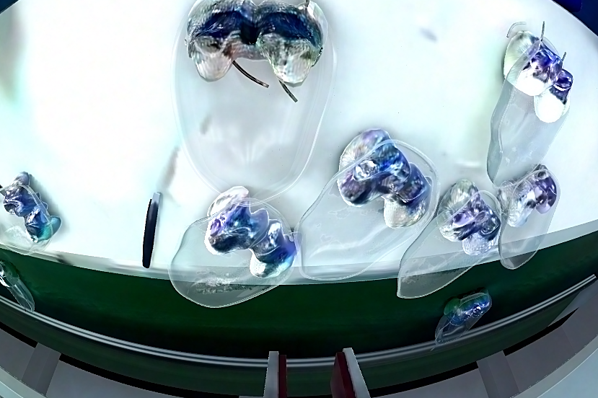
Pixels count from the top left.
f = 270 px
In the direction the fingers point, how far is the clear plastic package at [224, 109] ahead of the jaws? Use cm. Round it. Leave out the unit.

13

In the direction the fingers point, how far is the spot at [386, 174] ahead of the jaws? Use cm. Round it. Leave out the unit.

12

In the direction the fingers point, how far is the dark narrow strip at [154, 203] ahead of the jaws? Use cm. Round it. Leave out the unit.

16

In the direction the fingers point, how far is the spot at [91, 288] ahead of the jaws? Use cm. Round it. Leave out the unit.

23

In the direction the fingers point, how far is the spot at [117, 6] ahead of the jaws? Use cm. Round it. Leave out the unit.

10

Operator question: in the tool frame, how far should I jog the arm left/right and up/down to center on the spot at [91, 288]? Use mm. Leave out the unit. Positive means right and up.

[-333, -153]

